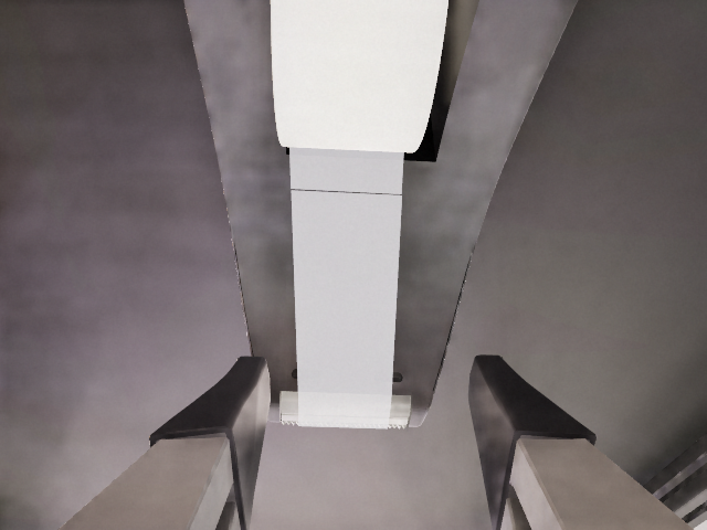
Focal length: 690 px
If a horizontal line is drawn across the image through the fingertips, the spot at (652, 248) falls above it.
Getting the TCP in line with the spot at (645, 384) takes 107 mm to the right and 86 mm down.
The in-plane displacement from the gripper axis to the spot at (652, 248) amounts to 84 mm to the right and 13 mm down.
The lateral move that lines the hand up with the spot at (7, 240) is 103 mm to the left.
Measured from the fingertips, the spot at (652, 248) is 113 mm away.
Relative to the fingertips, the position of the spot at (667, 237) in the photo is higher.
